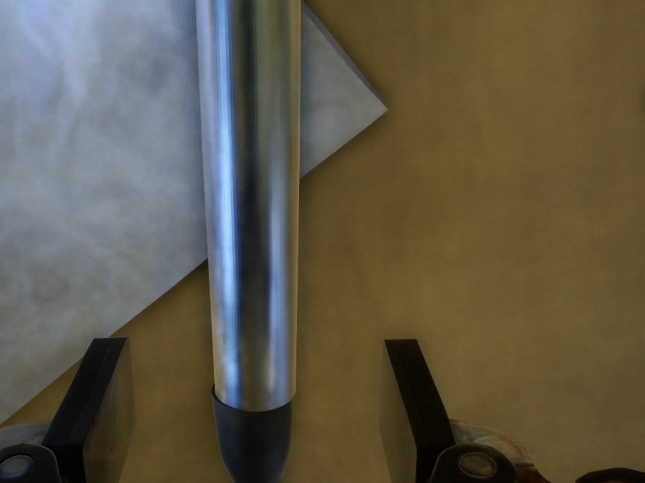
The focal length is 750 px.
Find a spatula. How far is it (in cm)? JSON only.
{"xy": [268, 97], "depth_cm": 14.5}
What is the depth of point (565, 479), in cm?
20.7
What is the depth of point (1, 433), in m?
0.125
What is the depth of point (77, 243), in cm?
18.1
